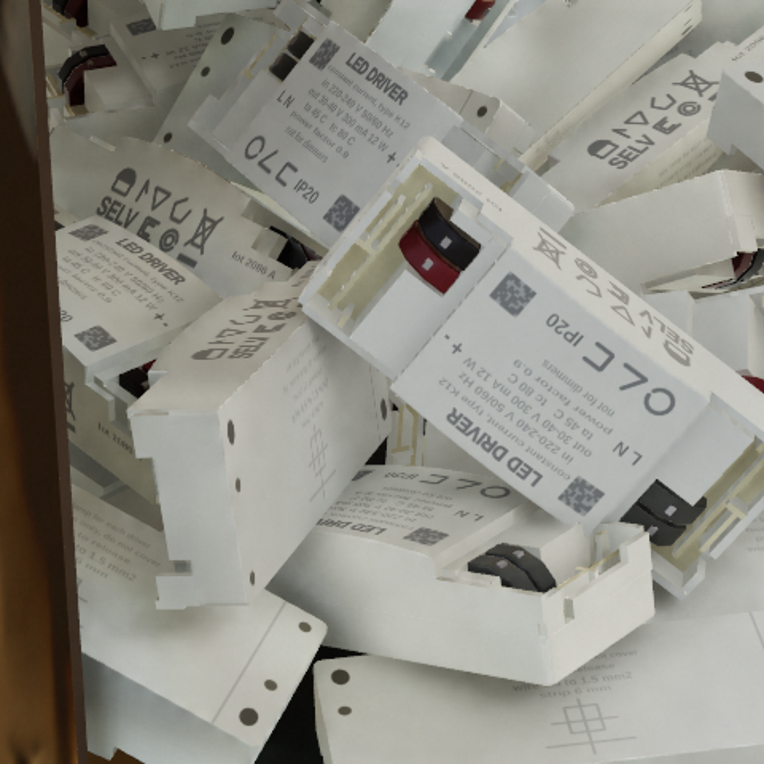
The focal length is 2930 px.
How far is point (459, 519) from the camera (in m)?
0.540
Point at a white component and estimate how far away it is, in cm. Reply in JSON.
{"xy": [682, 446], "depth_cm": 53.6}
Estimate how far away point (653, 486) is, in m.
0.539
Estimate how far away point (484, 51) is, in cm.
65.0
